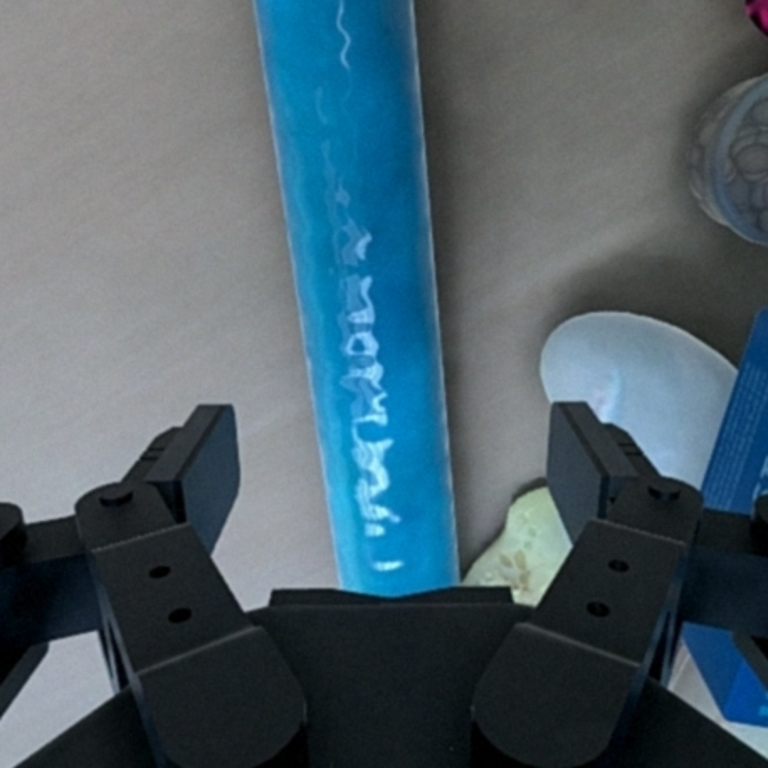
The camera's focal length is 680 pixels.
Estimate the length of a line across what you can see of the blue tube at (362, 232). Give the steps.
Physical size: about 4.3 cm
Endpoints: (289, 238), (431, 227)
Apparent size = sqrt((431 - 289)^2 + (238 - 227)^2) = 142 px
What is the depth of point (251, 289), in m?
0.246
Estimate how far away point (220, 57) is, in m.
0.221
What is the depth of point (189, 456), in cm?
12.3
